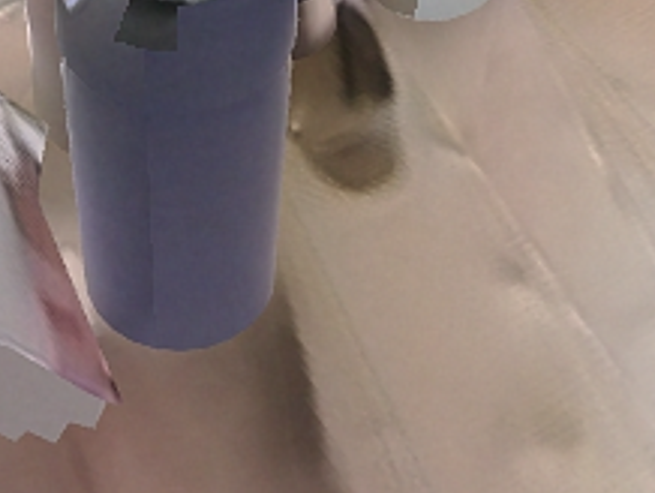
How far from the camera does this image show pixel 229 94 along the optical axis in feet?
2.671

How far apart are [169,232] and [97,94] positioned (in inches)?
2.67

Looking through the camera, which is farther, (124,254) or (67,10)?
(124,254)

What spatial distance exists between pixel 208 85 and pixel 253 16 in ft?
0.093

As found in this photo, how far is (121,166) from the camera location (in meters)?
0.845

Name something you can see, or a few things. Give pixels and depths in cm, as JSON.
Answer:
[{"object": "purple-blue flask", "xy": [193, 223], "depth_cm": 86.7}]

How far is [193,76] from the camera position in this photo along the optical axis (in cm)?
80.1

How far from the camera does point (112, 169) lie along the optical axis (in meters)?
0.851

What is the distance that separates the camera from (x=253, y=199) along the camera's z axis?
0.874 metres

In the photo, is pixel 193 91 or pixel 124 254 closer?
pixel 193 91

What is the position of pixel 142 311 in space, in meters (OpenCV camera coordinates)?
(-0.071, 0.025, 0.915)

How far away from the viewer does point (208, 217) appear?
2.841 feet

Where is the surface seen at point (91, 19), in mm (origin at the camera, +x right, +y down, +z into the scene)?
(-78, -75, 796)

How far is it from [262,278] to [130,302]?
0.172 feet

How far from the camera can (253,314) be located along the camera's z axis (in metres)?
0.938

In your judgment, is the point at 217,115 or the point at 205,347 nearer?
the point at 217,115

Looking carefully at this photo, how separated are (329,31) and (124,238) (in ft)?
0.648

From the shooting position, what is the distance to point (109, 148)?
0.842m
